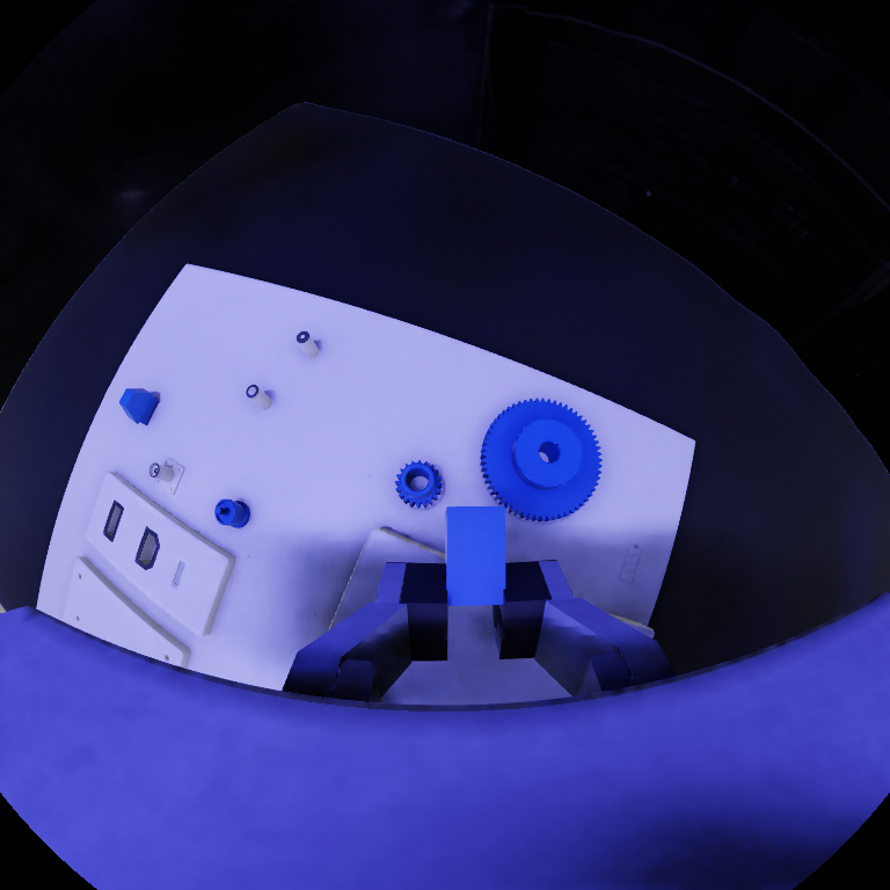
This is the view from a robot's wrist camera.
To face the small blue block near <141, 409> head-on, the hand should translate 20 cm to the left and 3 cm up.
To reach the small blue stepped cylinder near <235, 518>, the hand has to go left.
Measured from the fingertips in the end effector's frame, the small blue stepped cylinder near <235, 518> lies 11 cm to the left, 3 cm down and 8 cm forward.
